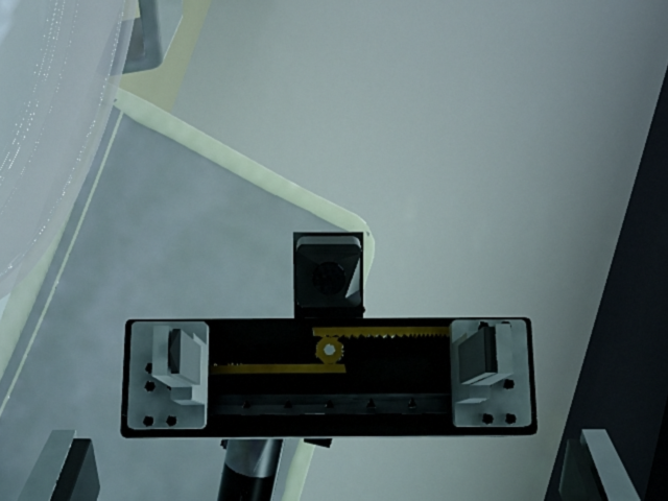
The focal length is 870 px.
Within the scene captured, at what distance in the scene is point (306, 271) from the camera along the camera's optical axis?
1.038ft

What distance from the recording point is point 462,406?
0.305 metres

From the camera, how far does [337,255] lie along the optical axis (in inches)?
12.44

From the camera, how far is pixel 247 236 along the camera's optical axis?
0.875 metres

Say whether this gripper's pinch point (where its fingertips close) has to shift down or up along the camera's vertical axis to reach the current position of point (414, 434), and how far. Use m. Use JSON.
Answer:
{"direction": "down", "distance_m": 0.030}

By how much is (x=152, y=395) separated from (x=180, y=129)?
1.860 ft

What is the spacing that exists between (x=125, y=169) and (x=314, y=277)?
21.59 inches

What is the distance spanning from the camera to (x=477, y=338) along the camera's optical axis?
9.60 inches

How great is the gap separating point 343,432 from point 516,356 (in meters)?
0.068

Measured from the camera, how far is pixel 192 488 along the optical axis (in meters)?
0.815

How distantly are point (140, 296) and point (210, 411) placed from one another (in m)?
0.527

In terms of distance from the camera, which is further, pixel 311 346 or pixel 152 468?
pixel 152 468

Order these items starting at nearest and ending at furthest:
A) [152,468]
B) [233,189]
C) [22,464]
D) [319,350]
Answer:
[319,350] < [22,464] < [152,468] < [233,189]

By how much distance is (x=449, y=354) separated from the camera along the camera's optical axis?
1.061ft

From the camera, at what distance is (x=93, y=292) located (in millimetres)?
800

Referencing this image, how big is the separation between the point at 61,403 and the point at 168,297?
5.46 inches

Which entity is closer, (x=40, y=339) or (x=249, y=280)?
(x=40, y=339)

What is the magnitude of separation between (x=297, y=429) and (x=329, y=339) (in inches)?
1.37

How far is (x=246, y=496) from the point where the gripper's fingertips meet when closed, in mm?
396

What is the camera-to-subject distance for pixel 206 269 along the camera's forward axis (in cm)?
85.4

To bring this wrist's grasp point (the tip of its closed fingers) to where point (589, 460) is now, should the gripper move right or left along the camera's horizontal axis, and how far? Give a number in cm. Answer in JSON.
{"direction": "right", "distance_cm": 4.4}

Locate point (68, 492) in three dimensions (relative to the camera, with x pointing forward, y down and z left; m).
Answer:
(0.139, 0.039, 0.043)

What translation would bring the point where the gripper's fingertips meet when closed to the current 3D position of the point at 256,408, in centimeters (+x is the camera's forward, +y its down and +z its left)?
(16.0, 2.0, 2.7)

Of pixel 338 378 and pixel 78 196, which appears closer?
pixel 338 378

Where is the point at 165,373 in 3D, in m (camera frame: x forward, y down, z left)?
(0.229, 0.033, 0.045)

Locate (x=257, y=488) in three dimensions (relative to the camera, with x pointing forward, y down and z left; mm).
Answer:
(529, 146, 47)

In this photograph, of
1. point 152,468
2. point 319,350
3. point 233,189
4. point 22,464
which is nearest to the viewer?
point 319,350
